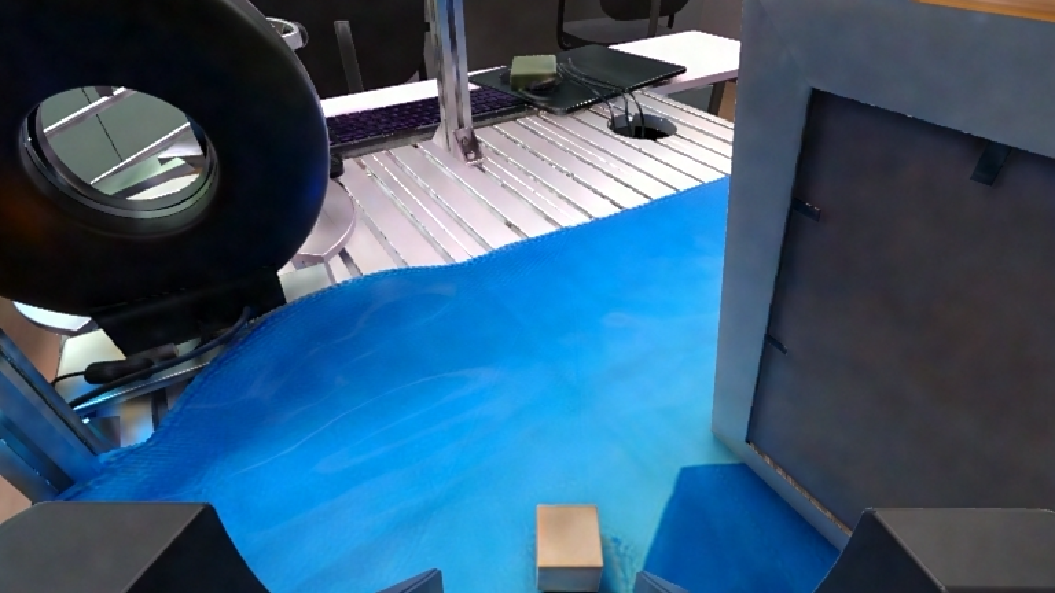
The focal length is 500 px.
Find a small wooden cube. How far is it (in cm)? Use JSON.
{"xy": [558, 559], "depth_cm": 23.0}
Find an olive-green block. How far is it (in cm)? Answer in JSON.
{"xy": [533, 73], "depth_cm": 79.6}
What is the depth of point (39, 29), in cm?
25.1
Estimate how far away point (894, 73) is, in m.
0.11
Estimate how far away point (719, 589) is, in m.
0.25
